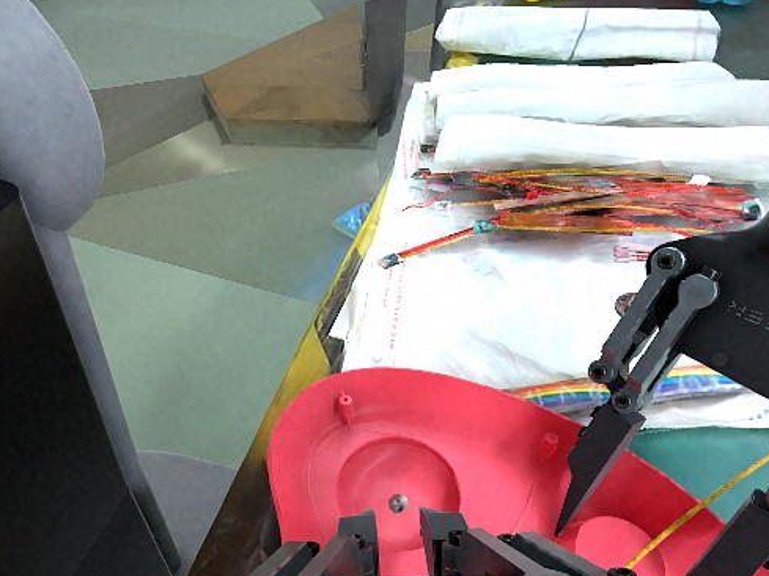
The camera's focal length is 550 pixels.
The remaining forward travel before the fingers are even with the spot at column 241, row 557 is 2 centimetres.
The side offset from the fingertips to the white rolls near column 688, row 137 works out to 22 centimetres to the right.
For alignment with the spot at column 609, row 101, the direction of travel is right.
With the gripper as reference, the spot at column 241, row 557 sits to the left.
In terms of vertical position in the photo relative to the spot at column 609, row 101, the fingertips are further down.
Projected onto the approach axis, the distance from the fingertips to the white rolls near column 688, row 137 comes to 18 centimetres.
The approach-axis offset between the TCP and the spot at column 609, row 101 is 23 centimetres.
